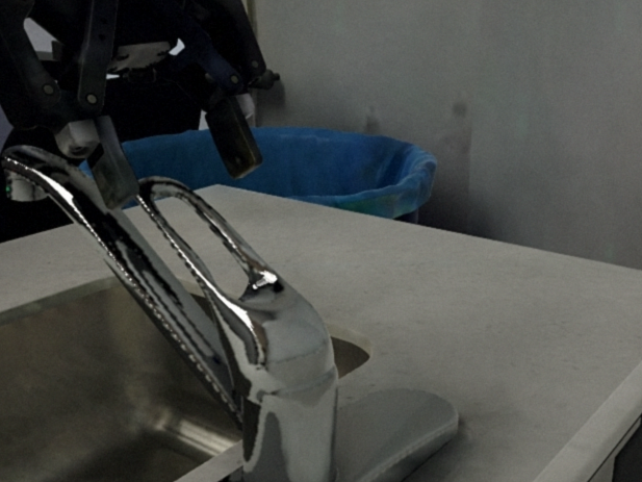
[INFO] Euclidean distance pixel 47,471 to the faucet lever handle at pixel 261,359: 41.3 cm
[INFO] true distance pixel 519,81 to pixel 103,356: 76.5 cm
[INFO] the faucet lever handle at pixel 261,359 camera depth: 35.5 cm
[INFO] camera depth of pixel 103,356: 73.4 cm
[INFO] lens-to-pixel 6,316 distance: 63.9 cm
